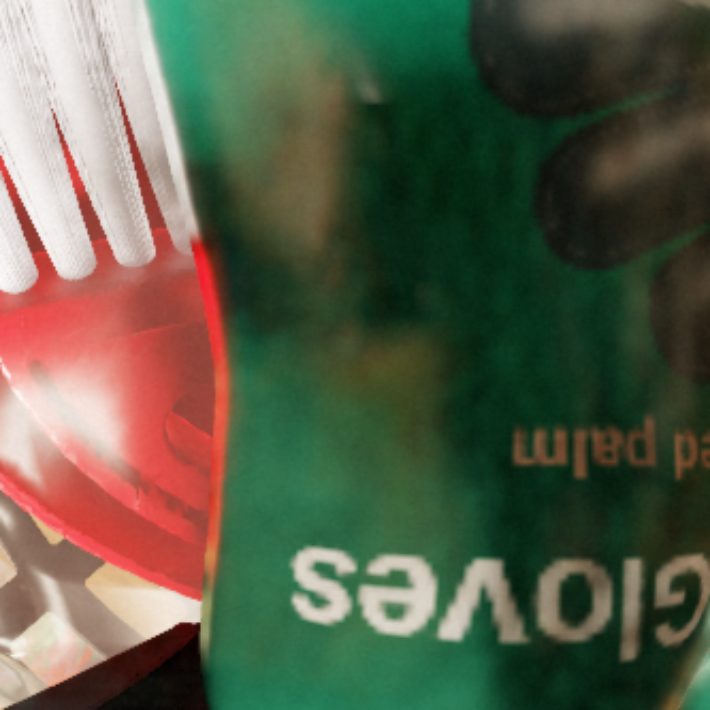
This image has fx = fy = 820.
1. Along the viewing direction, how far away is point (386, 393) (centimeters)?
6.3 centimetres.
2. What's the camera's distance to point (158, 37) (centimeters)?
5.9 centimetres.
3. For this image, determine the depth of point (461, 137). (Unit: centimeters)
5.5 centimetres.
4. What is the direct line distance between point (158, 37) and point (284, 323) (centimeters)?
2.5 centimetres.
